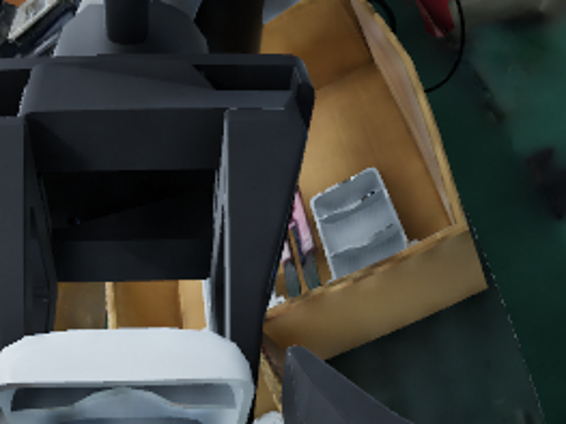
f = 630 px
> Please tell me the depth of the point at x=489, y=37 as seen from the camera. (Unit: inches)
55.6 inches.
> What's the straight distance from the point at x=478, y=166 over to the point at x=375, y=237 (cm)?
97.7 centimetres.
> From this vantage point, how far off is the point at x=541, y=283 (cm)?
104.4 centimetres.
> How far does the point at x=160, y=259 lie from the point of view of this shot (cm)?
18.8 centimetres.
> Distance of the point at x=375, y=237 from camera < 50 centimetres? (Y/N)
Y.
